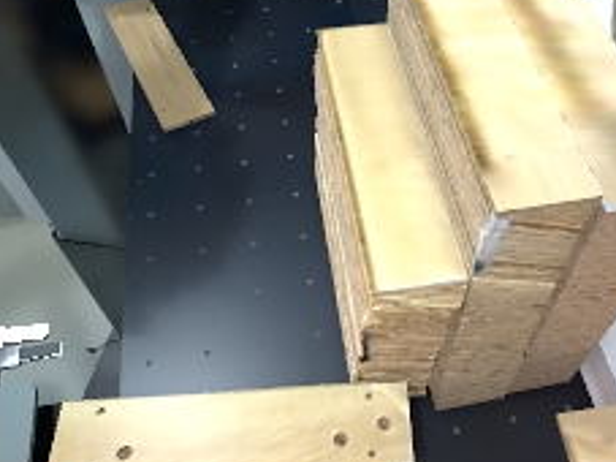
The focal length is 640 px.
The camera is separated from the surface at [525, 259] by fifty-six centimetres.
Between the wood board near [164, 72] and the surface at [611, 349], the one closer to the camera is the surface at [611, 349].
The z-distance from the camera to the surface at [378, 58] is seventy-six centimetres.
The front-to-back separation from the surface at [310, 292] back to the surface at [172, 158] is seventeen centimetres.
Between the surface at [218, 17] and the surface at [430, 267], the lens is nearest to the surface at [430, 267].
